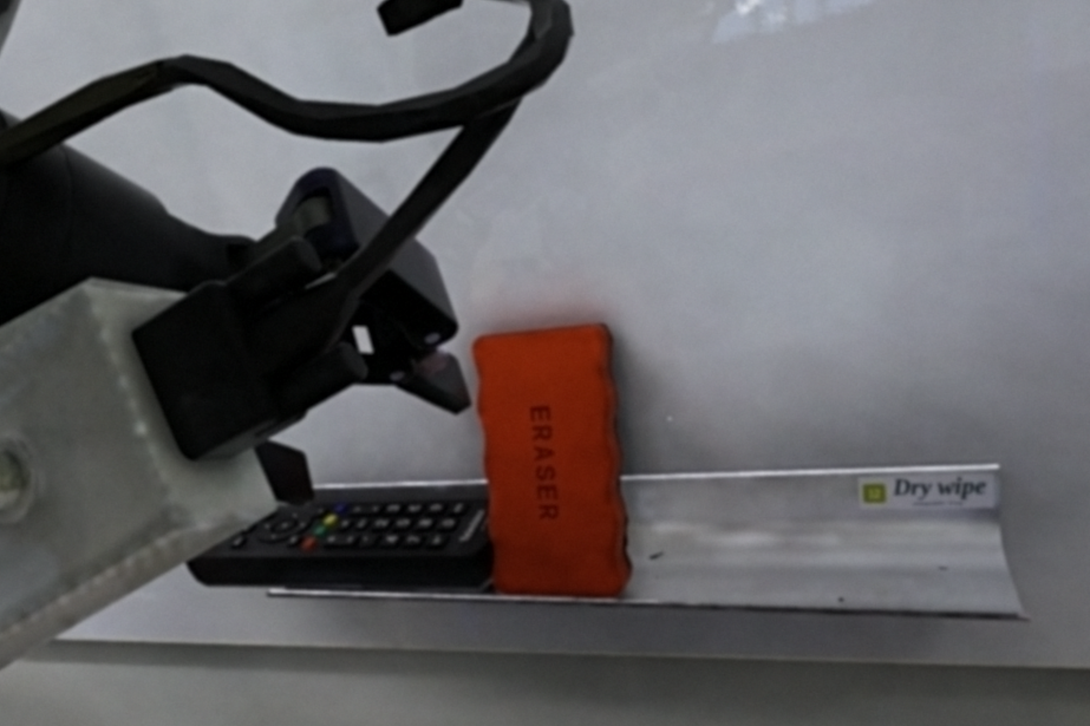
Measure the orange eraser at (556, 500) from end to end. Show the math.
Physical span ≈ 10.9 cm
Endpoints: (540, 329), (565, 595)
Span in pixels = √((565 − 540)² + (595 − 329)²) = 267 px
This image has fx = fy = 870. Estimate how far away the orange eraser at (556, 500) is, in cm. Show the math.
Depth = focal length × physical span / span in pixels = 870 × 10.9 / 267 = 35.5 cm
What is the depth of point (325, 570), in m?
0.401
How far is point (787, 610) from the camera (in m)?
0.320
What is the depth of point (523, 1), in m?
0.151
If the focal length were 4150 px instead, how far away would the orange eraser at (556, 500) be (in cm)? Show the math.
Depth = focal length × physical span / span in pixels = 4150 × 10.9 / 267 = 169.4 cm
